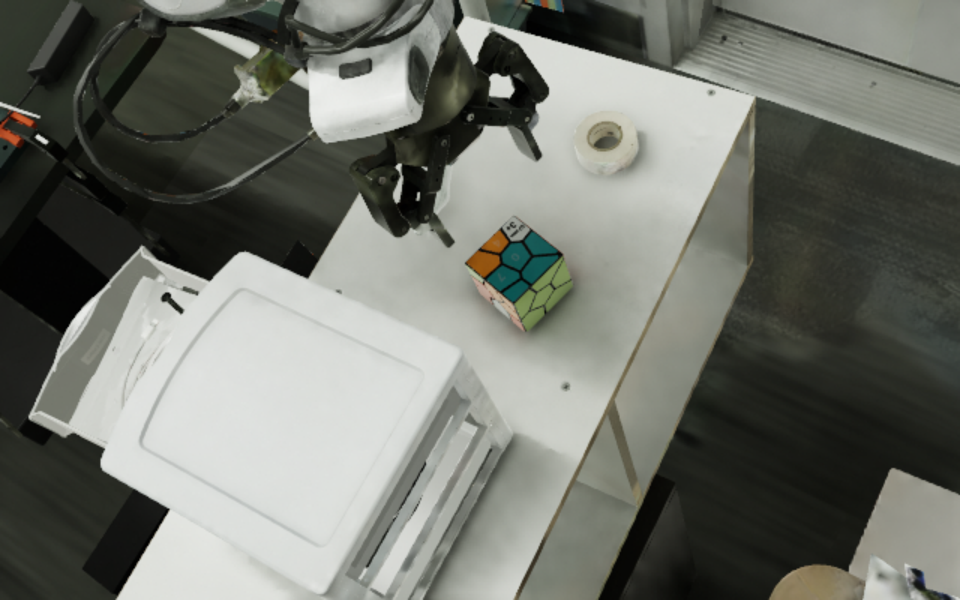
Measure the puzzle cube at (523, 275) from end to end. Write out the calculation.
Real size ≈ 7.7 cm
Edges: (488, 240), (553, 305)
Apparent size = √((553 - 488)² + (305 - 240)²) = 92 px
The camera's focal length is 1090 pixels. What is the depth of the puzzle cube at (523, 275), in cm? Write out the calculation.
Distance from the camera = focal length × real size / apparent size = 1090 × 7.7 / 92 = 91.2 cm
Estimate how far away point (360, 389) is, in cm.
72.0
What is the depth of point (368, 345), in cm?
73.1
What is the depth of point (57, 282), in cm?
132.5
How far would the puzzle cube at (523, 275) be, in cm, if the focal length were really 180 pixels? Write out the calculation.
Distance from the camera = focal length × real size / apparent size = 180 × 7.7 / 92 = 15.1 cm
